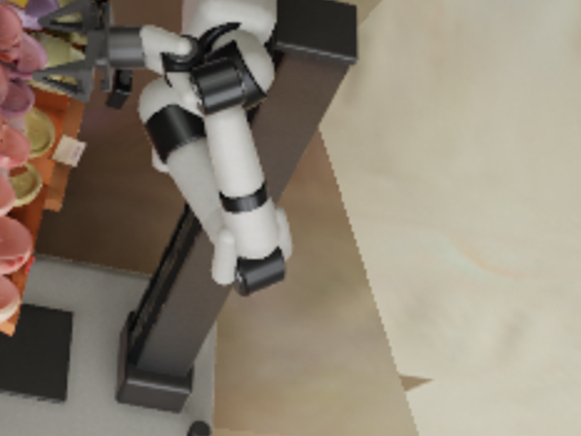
Input: Camera-wise, pixel column 415, row 21 or pixel column 268, row 357, which is closer?
Output: pixel column 268, row 357
Input: Compute the depth of pixel column 91, row 325 in camera coordinates. (in metres) Number only.
Output: 3.77
Input: What's the additional depth of pixel column 305, row 3 compared with pixel column 215, row 108, in metres? Number only.
Output: 0.41
Input: Compared to pixel column 245, row 11, how much farther from the lens is pixel column 487, row 417, in metres? Number only.
Output: 1.37
Input: How far off is pixel column 91, row 325 from pixel column 215, row 108, in metres? Number only.
Output: 1.29
